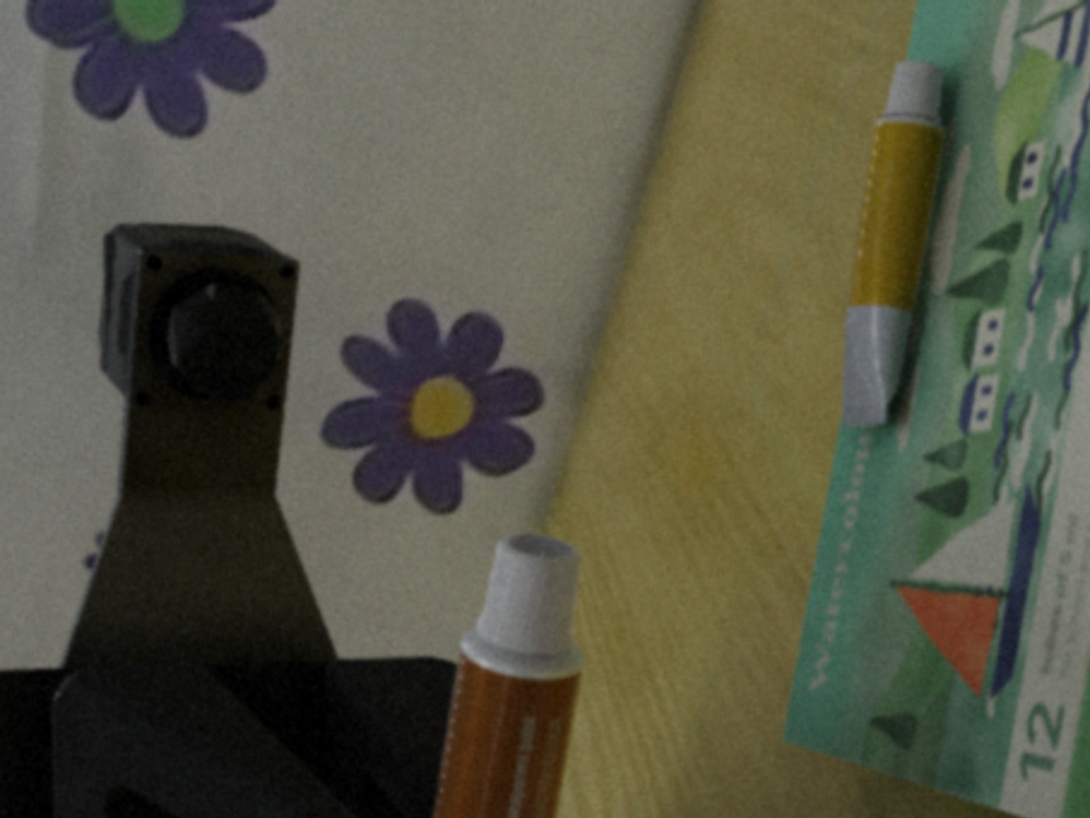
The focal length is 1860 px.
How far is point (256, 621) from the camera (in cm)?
29.7
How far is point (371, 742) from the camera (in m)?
0.252
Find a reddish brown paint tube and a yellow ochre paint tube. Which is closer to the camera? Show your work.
Reddish brown paint tube: pixel (484, 768), depth ≈ 18.6 cm
Yellow ochre paint tube: pixel (869, 340), depth ≈ 32.4 cm
Depths: 18.6 < 32.4
Answer: reddish brown paint tube
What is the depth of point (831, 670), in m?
0.335
